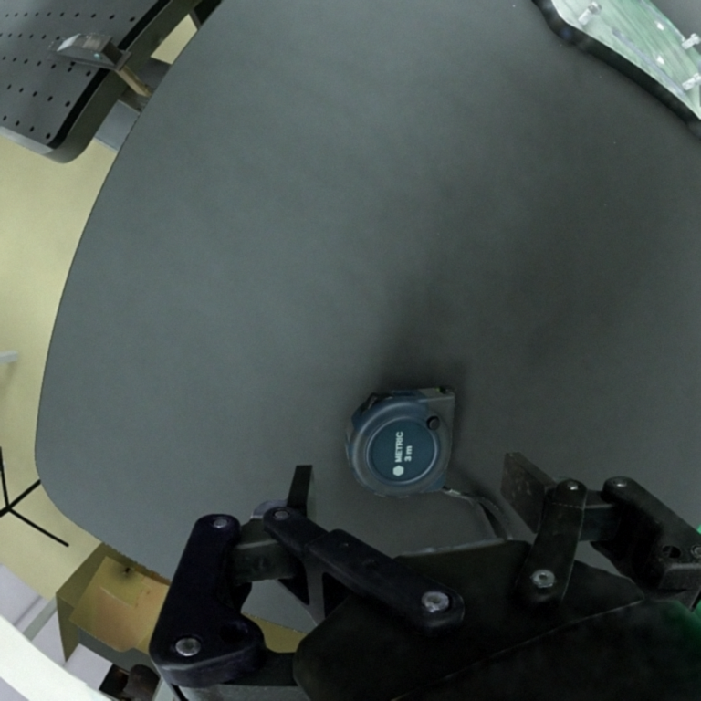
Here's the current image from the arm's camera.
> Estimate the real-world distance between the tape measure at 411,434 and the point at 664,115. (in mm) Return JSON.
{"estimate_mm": 376}
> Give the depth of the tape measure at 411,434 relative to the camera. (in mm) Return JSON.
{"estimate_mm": 191}
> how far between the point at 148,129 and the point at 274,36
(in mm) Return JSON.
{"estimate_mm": 111}
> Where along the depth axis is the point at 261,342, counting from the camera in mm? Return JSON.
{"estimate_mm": 214}
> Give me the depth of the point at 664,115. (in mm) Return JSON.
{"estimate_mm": 197}
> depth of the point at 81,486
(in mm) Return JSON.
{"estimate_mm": 223}
